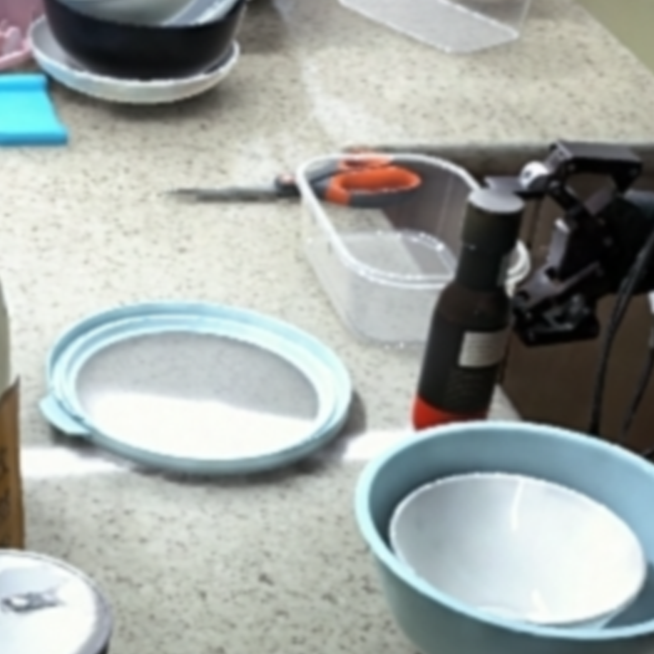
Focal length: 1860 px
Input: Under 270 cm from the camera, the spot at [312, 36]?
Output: Yes
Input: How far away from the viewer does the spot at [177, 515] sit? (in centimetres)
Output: About 103.8 cm
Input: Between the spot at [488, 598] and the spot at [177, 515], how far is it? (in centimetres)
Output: About 18.0 cm
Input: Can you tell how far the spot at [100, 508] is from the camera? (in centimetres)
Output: About 103.5 cm
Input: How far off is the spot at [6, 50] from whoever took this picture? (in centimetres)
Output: About 156.8 cm
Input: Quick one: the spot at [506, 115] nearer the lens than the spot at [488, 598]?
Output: No
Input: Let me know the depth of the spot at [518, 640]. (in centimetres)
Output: About 86.5 cm
